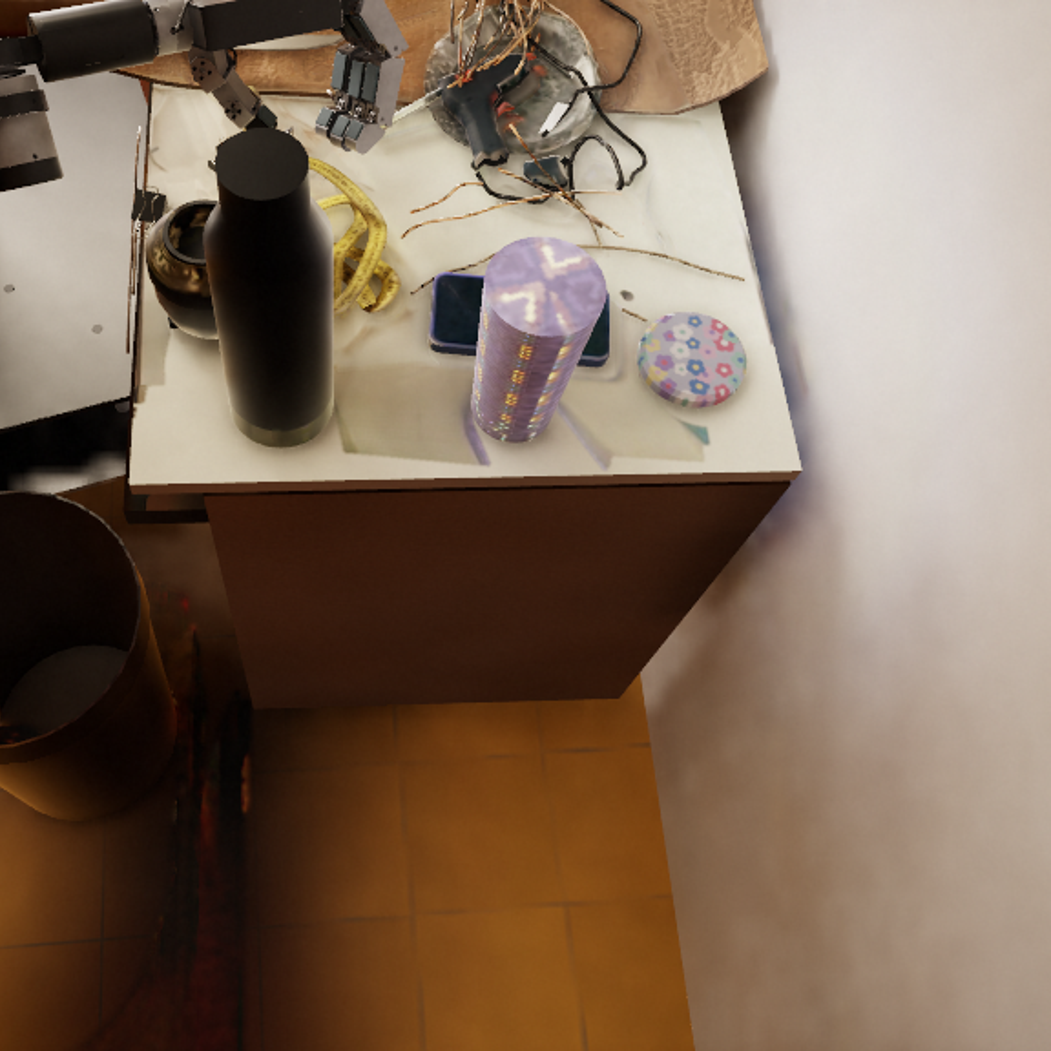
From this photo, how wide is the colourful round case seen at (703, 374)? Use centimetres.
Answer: 9.2 cm.
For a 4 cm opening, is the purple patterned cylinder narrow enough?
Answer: No.
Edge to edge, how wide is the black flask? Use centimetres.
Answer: 8.7 cm.
